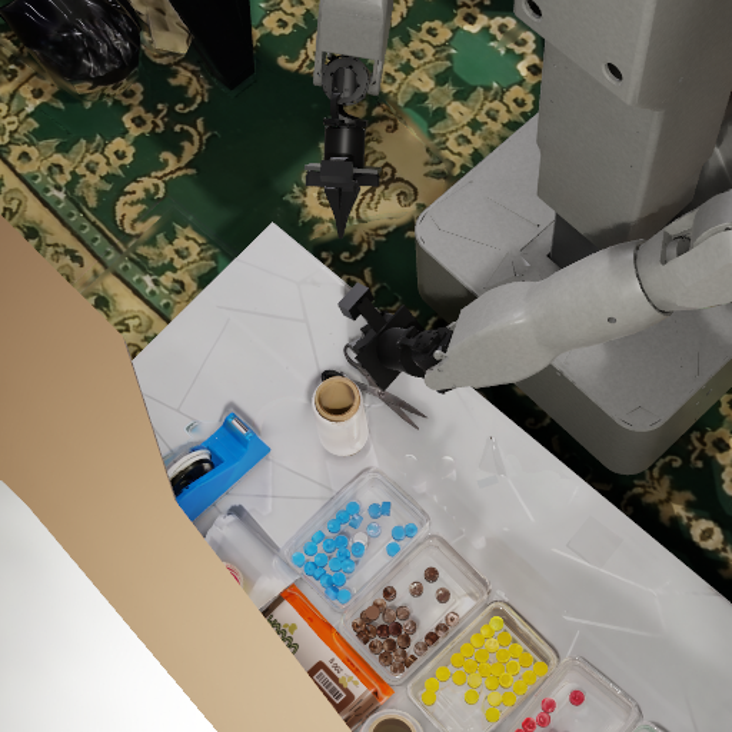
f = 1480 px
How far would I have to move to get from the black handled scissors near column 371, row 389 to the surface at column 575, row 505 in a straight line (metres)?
Just about 0.33 m.

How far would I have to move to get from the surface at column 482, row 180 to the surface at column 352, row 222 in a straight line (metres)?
Just about 0.34 m.

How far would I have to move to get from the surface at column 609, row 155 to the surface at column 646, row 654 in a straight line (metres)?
Just about 0.65 m.

